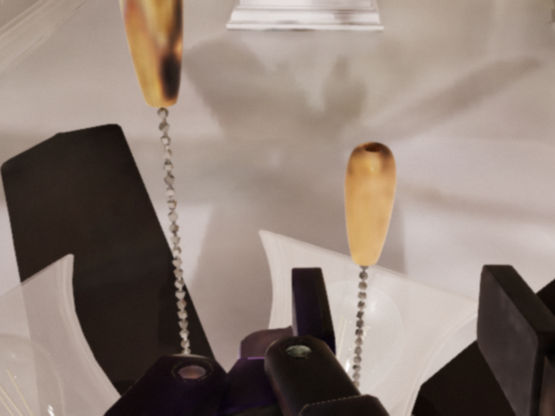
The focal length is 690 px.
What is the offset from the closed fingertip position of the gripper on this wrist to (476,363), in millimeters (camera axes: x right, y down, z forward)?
(125, 98, 366)

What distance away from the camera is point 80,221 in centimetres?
69.6

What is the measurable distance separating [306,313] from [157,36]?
0.08 m

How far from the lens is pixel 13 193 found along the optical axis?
2.488 ft

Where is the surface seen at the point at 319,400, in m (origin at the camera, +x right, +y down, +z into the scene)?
(0.006, 0.030, 0.106)

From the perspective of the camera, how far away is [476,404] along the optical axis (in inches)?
19.47

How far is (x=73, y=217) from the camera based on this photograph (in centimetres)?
70.3

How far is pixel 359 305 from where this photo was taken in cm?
24.0

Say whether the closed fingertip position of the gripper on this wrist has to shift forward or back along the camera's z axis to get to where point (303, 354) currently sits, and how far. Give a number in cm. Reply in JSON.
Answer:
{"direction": "back", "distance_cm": 5.0}

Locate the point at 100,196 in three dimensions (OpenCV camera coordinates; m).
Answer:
(-0.186, -0.012, 0.725)

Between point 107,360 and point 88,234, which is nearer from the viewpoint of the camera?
point 107,360

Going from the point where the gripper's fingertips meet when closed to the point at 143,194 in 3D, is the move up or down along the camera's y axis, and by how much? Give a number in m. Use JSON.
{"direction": "up", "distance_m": 0.037}

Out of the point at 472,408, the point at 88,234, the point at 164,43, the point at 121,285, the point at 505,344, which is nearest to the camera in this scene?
the point at 505,344

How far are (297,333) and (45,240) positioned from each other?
0.59 m

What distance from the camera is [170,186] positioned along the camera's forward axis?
0.669 feet

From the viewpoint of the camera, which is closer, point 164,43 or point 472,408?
point 164,43

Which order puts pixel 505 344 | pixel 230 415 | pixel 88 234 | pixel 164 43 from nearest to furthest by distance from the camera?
pixel 230 415, pixel 505 344, pixel 164 43, pixel 88 234

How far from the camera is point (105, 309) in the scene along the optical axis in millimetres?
586

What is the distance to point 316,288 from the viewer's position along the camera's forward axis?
15.2 centimetres

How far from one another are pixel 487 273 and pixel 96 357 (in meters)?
0.44

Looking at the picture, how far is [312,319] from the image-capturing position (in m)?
0.14

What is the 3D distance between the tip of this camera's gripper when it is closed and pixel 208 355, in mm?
376

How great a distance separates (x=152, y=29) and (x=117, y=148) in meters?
0.65

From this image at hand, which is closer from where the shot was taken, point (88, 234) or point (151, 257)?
point (151, 257)

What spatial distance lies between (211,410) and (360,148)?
0.382 feet

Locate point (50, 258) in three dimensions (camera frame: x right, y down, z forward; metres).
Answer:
(-0.215, 0.048, 0.655)

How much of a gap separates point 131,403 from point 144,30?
3.96 inches
